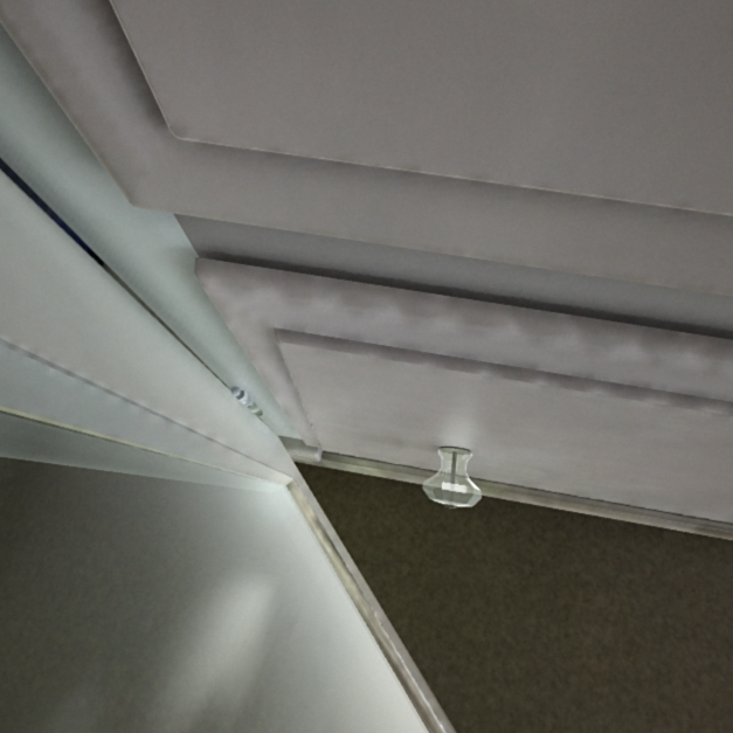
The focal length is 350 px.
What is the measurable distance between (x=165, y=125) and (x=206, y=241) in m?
0.04

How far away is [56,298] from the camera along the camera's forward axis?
5.8 cm

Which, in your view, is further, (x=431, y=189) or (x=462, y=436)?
(x=462, y=436)

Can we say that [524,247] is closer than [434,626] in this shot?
Yes

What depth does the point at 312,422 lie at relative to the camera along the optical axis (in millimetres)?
208

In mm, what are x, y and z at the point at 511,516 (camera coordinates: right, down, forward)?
(177, 189, 431)

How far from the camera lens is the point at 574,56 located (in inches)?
1.28

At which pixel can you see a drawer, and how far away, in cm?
[327,358], 11.1 cm

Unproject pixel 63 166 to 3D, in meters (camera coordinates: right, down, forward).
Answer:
(-0.065, -0.042, 0.073)

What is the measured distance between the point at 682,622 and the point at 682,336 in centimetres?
51.7

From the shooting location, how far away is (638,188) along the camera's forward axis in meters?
0.04

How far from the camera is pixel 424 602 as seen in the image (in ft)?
1.27

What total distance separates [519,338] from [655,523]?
0.50 meters

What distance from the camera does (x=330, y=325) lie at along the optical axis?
0.325 feet

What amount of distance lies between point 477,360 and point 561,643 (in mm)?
459

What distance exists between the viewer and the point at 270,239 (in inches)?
3.32

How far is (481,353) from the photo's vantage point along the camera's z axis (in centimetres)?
10.2

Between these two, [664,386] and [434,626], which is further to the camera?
[434,626]
